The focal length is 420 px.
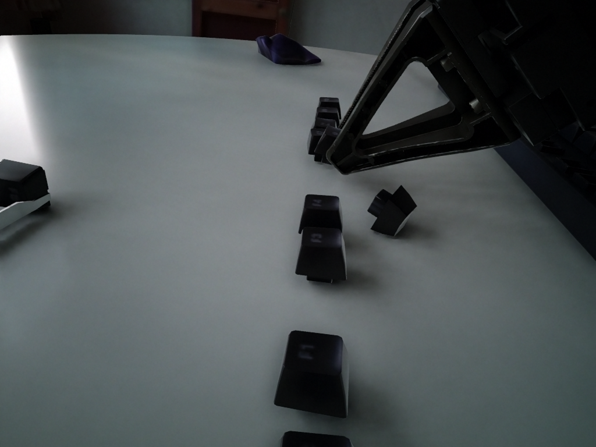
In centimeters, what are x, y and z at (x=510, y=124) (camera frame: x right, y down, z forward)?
(8.2, -3.8, 16.1)

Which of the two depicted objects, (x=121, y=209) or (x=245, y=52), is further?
(x=245, y=52)

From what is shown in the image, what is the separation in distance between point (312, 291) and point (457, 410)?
5.6 centimetres

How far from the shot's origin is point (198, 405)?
0.10 metres

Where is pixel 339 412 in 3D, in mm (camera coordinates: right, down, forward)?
(10, 43, 95)

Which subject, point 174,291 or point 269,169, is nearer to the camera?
point 174,291

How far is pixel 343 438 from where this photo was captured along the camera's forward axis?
0.264 feet

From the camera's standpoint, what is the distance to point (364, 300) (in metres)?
0.14

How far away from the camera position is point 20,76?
0.31 metres

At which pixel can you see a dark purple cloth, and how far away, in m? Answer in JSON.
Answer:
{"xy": [284, 49], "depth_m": 0.455}

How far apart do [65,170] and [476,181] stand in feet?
0.71

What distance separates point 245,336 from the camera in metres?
0.12

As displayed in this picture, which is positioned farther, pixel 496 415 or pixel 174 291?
pixel 174 291

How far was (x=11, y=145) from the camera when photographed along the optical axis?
21.3 cm

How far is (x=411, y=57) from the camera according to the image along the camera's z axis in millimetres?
158

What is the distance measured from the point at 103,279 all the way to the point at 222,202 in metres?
0.07

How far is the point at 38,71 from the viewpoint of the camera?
1.087ft

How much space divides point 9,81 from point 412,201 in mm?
302
